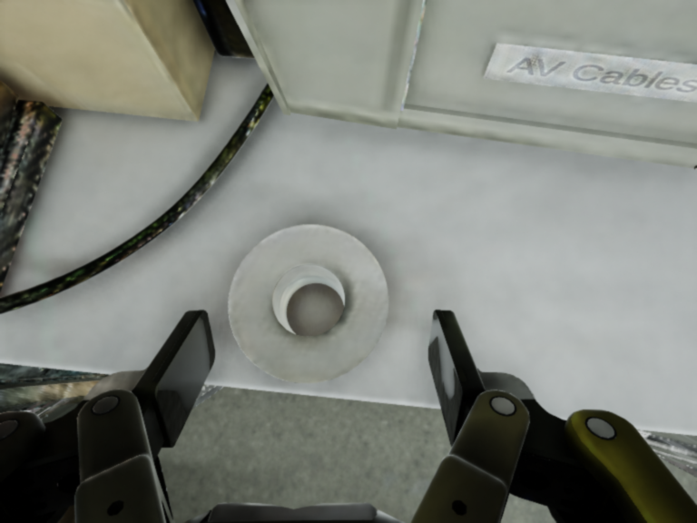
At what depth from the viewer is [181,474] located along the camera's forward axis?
1080 mm

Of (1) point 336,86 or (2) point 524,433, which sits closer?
(2) point 524,433

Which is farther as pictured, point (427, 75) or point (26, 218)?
point (26, 218)

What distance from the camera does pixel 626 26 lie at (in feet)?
0.303

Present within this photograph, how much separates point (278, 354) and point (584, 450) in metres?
0.081

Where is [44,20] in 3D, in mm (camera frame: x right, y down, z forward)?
(-100, -79, 125)

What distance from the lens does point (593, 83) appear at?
0.349ft

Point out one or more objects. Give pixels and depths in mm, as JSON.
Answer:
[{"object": "spool", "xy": [250, 301], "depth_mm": 120}, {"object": "thin dark cord", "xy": [24, 297], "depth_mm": 130}]

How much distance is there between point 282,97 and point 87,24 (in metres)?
0.068

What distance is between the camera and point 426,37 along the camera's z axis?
0.103 m

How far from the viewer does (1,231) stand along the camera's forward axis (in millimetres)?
148

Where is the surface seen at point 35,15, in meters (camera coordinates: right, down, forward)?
(-0.102, -0.080, 0.123)

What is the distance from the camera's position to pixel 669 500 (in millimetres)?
66

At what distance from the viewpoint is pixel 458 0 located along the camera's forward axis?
9.3 cm

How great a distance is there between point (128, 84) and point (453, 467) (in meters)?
0.174

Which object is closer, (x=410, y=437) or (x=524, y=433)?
(x=524, y=433)

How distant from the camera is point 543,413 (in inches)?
3.53

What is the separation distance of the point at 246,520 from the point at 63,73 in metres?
0.173
